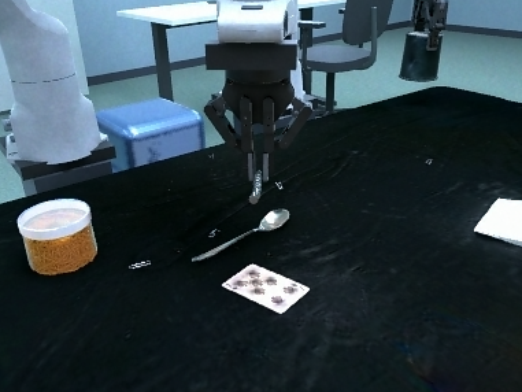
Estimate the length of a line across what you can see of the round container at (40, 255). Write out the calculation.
Actual span: about 8.1 cm
Opposite edges: (27, 257), (95, 243)
Apparent span = sqrt((95 - 27)^2 + (257 - 243)^2) = 69 px
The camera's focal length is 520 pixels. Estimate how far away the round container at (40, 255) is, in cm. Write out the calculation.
Depth = focal length * actual span / apparent span = 520 * 8.1 / 69 = 61.0 cm
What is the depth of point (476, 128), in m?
1.045
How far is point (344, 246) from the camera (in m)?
0.662
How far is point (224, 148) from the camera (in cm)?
99.5
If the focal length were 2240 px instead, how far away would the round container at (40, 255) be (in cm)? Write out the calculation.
Depth = focal length * actual span / apparent span = 2240 * 8.1 / 69 = 263.0 cm
